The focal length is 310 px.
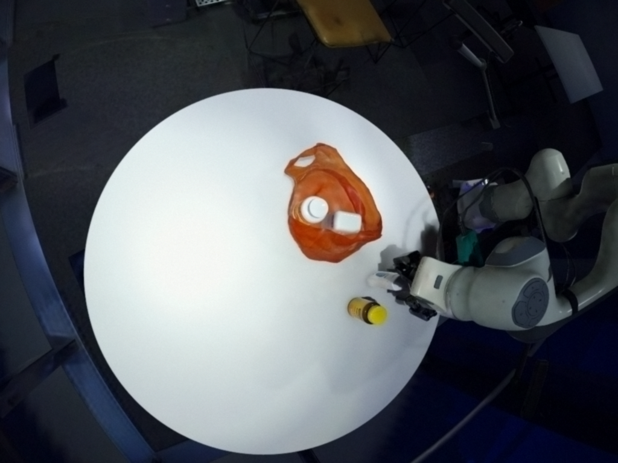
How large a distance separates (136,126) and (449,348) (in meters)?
2.170

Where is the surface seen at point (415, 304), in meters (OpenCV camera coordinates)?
(0.219, 0.151, 0.610)

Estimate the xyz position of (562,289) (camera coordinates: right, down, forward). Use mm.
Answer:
(423, 96, 399)

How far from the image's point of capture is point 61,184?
1357mm

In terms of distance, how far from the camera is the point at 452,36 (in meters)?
0.511

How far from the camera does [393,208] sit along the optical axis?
780 mm

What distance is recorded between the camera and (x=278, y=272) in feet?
2.229

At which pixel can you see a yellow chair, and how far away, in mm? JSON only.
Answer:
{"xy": [360, 17], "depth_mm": 1218}

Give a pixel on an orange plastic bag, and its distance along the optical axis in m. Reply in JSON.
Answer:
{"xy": [346, 185], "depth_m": 0.700}

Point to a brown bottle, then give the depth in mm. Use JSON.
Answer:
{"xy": [361, 310], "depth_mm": 659}

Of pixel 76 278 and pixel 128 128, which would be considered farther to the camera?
pixel 128 128

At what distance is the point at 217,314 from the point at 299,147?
0.417 meters

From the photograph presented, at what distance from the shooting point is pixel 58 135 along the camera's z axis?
134.8 cm

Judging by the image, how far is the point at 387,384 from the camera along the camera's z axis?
75.1cm

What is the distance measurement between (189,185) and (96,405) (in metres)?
1.627

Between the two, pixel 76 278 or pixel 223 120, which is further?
pixel 76 278

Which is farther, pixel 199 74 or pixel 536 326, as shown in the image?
pixel 199 74

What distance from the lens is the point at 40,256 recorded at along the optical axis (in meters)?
1.288

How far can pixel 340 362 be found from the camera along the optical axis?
71.3 cm

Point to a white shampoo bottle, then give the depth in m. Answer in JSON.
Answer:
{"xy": [372, 280], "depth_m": 0.713}

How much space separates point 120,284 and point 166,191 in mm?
221
